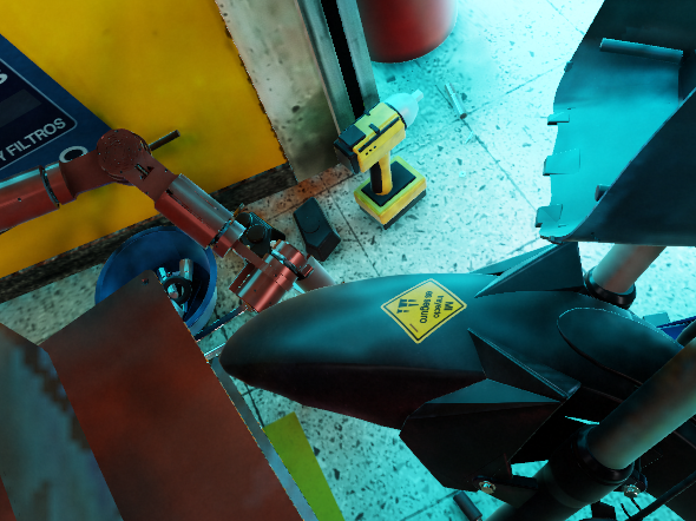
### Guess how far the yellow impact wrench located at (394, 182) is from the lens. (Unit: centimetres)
134

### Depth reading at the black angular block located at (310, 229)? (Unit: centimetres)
135

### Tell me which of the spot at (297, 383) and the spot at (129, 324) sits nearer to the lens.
spot at (297, 383)

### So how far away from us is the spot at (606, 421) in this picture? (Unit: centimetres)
52

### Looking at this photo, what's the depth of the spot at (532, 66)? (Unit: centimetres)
148

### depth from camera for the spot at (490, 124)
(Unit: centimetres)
144

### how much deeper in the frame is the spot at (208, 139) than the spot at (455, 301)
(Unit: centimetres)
66

